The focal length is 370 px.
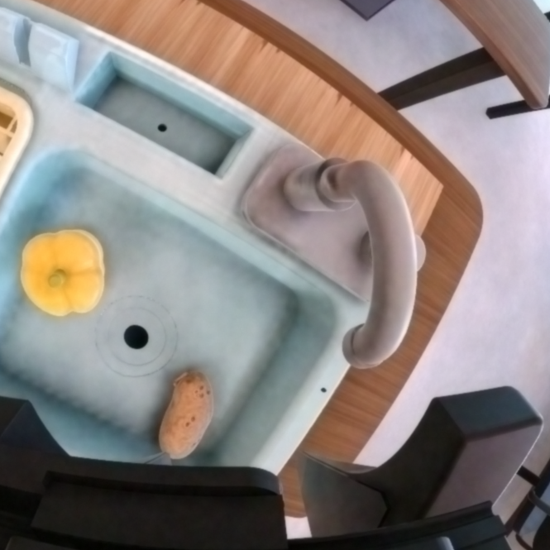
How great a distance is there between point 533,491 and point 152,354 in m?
1.801

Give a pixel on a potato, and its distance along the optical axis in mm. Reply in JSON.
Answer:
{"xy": [194, 388], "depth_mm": 231}

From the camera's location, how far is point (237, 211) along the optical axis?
19.7cm

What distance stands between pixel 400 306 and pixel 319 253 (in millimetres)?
88

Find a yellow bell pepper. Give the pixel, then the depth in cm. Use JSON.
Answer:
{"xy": [78, 270], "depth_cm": 17.4}

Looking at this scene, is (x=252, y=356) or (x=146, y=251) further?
(x=252, y=356)

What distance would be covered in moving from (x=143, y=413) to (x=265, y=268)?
5.63 inches

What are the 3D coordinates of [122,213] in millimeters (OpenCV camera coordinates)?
(-100, -41, 225)

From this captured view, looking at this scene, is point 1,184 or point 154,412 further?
point 154,412

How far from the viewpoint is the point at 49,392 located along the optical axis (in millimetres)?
224

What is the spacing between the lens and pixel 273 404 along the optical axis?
0.804 feet

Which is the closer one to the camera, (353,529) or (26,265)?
(353,529)

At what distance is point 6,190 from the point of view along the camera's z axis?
0.153m

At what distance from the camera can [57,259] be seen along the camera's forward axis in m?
0.167

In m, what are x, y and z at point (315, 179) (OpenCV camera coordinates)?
(0.018, -0.041, 0.156)

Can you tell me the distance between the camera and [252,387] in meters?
0.272

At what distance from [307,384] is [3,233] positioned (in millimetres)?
207

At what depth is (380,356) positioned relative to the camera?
135 mm

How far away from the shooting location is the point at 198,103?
7.56 inches
